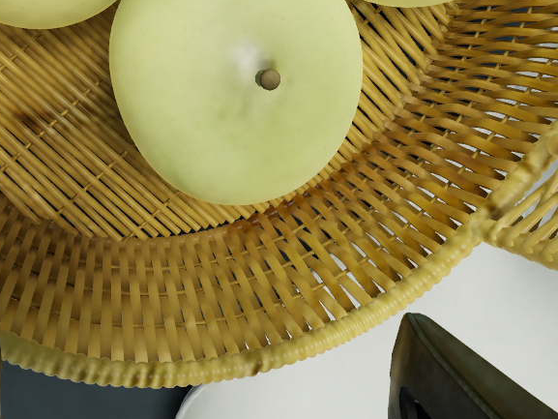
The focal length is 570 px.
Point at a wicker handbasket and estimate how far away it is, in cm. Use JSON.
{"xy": [53, 315], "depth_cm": 16.3}
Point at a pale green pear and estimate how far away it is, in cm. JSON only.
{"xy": [258, 57], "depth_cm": 13.2}
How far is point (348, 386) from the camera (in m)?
0.255
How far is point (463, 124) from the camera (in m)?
0.192
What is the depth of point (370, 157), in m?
0.219
